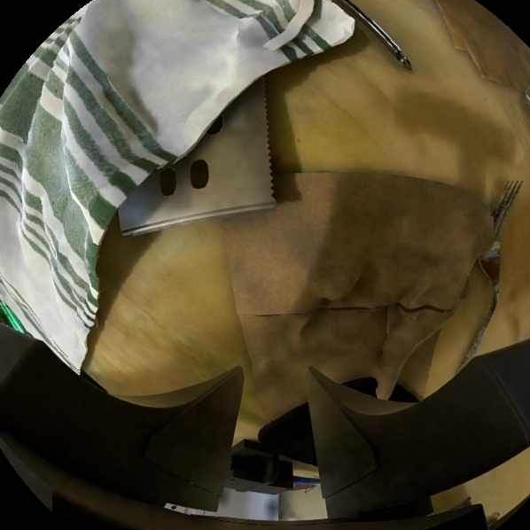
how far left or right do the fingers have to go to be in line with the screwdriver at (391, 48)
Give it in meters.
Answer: Right: 0.065 m
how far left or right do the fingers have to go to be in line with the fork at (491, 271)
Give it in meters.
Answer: Right: 0.159 m
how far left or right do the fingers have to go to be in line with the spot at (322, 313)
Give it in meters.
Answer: Right: 0.029 m
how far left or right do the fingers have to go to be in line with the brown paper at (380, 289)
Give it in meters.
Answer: Right: 0.064 m
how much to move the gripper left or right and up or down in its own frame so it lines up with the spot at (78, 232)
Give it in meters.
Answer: Left: 0.128 m / up: 0.078 m
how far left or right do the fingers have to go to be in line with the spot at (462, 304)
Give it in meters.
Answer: Right: 0.145 m
